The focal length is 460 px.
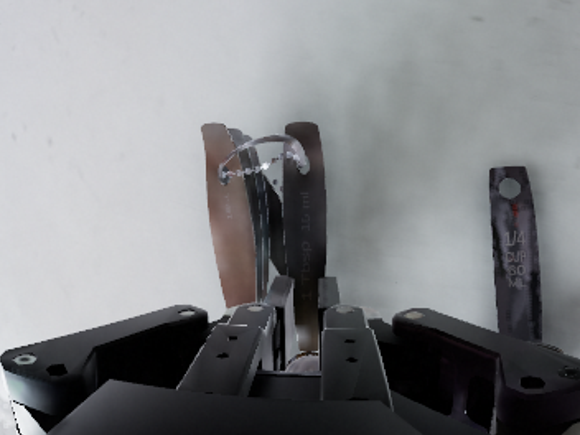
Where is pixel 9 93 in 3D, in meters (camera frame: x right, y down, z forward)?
(-0.169, -0.068, 0.233)

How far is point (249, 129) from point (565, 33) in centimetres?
14.1

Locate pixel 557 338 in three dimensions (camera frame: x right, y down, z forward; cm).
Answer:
(11.4, 5.6, 17.3)

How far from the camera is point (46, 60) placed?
0.726ft

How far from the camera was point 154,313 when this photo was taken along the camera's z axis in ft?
0.402

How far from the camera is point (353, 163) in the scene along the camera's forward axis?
185mm

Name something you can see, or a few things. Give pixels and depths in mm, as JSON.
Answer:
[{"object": "measuring spoons", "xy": [272, 234], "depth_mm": 177}]

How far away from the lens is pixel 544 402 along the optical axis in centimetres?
7.2

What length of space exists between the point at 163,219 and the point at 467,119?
0.467ft

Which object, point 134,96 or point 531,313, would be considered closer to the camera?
point 531,313

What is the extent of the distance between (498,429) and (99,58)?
227 millimetres

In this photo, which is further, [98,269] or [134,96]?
[98,269]

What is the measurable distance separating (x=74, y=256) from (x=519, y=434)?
22.5 cm

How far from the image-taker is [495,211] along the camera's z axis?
0.541 feet

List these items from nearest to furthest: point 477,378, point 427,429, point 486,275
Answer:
point 427,429
point 477,378
point 486,275

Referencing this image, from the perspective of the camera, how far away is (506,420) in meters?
0.076

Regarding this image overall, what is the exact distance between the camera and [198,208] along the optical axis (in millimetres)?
207

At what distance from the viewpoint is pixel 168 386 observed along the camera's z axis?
0.412 feet
